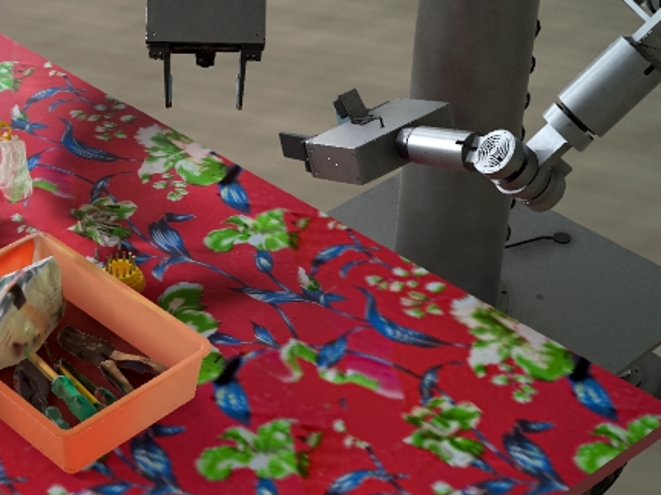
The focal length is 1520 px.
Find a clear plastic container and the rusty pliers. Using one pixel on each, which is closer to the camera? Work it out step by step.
Clear plastic container: at (3, 190), depth ≈ 192.0 cm
Rusty pliers: at (71, 337), depth ≈ 165.9 cm
Comparison: 165.9 < 192.0
Answer: rusty pliers
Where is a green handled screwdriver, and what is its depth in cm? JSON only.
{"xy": [69, 390], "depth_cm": 158.3}
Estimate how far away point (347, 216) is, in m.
2.458
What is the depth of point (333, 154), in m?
1.682
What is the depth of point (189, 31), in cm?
193.4
